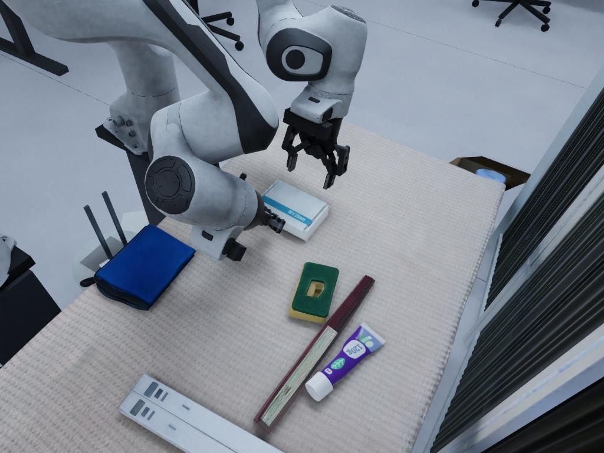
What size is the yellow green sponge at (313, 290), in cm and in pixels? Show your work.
Physical span ≈ 11.0 cm
Edges: (306, 320), (320, 264)
Apparent span = sqrt((320 - 306)^2 + (320 - 264)^2) = 58 px
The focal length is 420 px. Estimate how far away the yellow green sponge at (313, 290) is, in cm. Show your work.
Depth = focal length * physical span / apparent span = 420 * 11.0 / 58 = 79.7 cm
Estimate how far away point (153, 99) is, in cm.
91.7
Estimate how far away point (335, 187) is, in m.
0.990
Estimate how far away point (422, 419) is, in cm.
66.5
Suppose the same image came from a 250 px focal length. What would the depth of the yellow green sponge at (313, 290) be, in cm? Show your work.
Depth = focal length * physical span / apparent span = 250 * 11.0 / 58 = 47.4 cm
